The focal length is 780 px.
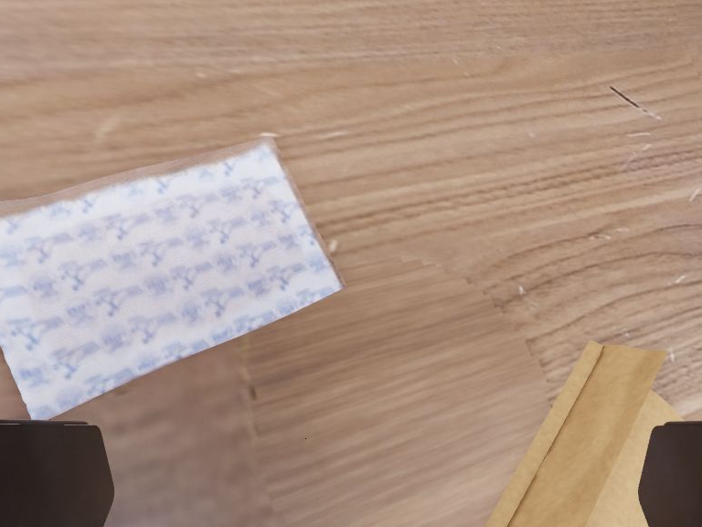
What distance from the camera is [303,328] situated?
29.8cm

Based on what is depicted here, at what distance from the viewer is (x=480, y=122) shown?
1.243 feet

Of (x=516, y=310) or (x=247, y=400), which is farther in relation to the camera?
(x=516, y=310)

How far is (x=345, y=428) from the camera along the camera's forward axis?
0.292 meters

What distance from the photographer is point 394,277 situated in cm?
32.5

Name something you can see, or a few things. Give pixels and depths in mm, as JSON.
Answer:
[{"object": "white rectangular packet", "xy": [122, 260], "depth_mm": 273}]

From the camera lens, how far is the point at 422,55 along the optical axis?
0.377 m

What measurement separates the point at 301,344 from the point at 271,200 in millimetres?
59

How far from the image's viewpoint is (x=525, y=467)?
0.319m

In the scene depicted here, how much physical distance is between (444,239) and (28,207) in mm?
169

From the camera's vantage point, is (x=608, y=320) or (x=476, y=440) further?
(x=608, y=320)

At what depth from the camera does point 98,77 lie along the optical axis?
0.976ft

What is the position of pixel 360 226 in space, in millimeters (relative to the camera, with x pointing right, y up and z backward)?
(4, 16, -326)

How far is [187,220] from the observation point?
290 millimetres

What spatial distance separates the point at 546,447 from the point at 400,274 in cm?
9.5

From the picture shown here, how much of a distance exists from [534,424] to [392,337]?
7.4cm

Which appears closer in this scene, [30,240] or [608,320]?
[30,240]

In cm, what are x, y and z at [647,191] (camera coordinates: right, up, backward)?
(16.1, 3.9, -41.7)
